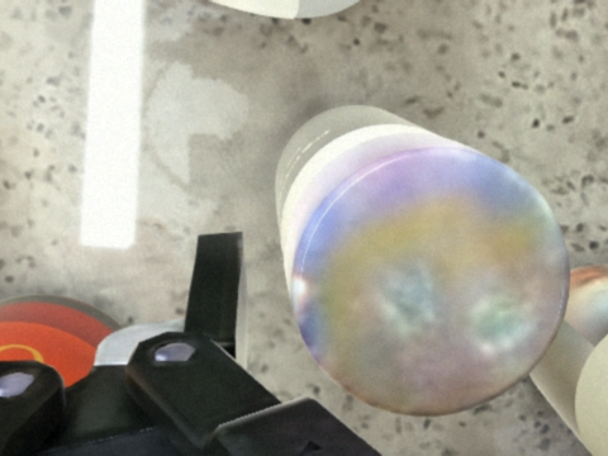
the surface at 58,438 depth from viewpoint (centimetres) = 11.1
the surface at 99,120 range from camera (centimetres) = 28.1
the surface at 18,50 distance to camera (centimetres) = 27.6
the surface at 335,72 depth value (centimetres) = 28.1
Euclidean distance the surface at 115,188 to the surface at 431,93 (centimetres) = 9.7
the surface at 115,188 range from camera (centimetres) = 28.4
